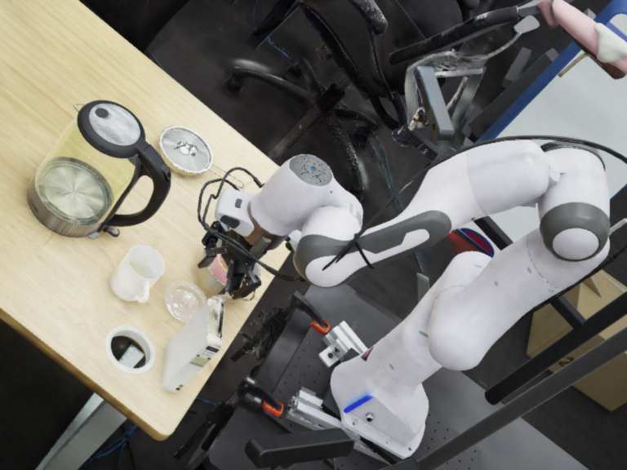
more remote of the narrow box near (190,348) and the steel lid near (176,144)	the steel lid
length of the white mug near (132,276)	11 cm
width of the electric kettle near (113,135)	21 cm
the white mug near (132,276) measured width	7 cm
closest to lens, the electric kettle near (113,135) or the office chair near (390,65)	the electric kettle
